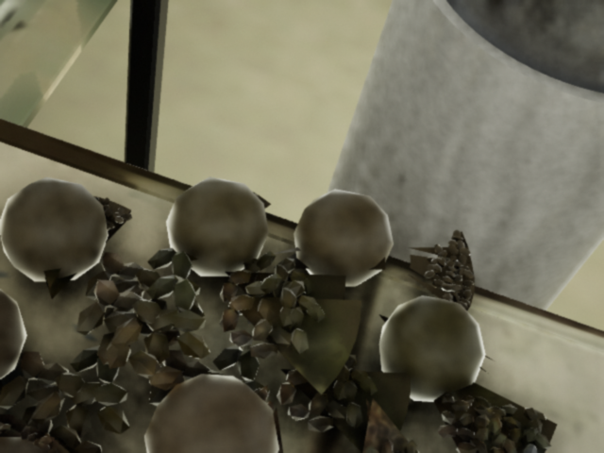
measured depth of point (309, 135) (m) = 1.507
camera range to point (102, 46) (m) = 1.541
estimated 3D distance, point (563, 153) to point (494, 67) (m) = 0.057
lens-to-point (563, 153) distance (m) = 0.407
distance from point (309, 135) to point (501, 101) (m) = 1.119
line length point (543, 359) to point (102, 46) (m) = 1.366
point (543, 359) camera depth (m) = 0.313
